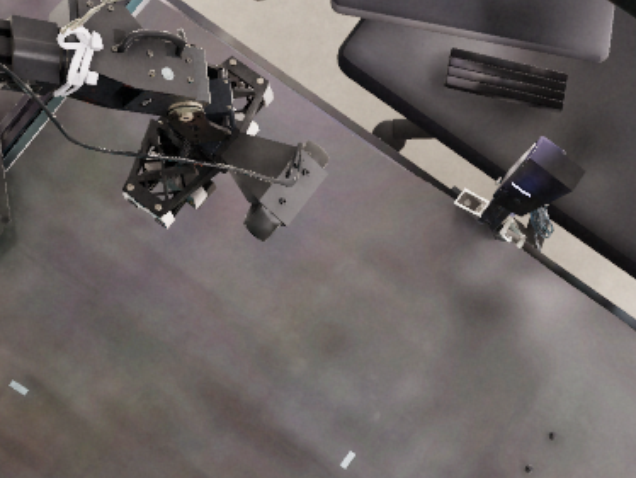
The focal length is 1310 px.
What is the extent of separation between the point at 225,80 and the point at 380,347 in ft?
1.143

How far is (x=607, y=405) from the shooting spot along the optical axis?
127.0 cm

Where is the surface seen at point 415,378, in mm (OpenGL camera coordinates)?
(95, -136, -1262)

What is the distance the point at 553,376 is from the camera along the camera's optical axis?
4.175 feet

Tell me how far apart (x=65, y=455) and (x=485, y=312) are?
425mm

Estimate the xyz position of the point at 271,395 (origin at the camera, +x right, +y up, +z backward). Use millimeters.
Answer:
(-45, -150, -1248)

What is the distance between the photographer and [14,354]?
1238 millimetres

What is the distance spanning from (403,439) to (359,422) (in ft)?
0.150

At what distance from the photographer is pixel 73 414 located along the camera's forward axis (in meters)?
1.229

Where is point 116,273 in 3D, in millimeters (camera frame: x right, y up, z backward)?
(-193, -33, -1264)

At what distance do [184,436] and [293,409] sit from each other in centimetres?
10.6

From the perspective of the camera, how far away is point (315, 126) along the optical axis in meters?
1.312

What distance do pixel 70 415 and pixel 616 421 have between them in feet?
1.729

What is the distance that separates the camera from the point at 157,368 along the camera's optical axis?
124.6cm

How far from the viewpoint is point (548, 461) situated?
1.253m

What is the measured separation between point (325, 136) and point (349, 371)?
0.237m

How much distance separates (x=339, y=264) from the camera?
128.2 centimetres

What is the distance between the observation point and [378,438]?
49.06 inches
